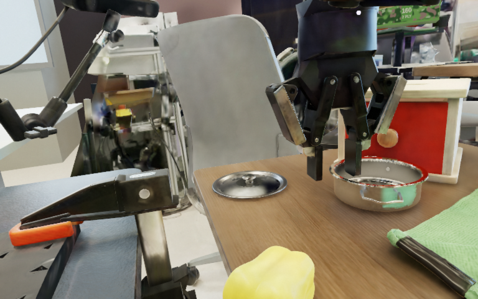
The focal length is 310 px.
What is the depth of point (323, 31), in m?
0.27
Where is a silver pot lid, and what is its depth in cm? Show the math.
Pixel: (235, 180)
Endpoints: (212, 185), (287, 185)
Apparent span = 287 - 212 = 75 px
Actual span ≈ 9.8 cm
Distance = focal length * actual span / apparent span = 310 * 9.8 / 75 = 40.5 cm
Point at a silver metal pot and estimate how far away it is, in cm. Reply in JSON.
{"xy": [396, 190], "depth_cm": 30.0}
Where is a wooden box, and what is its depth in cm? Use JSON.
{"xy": [438, 86], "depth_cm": 37.7}
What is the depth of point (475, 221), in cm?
27.8
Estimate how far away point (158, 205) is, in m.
0.22
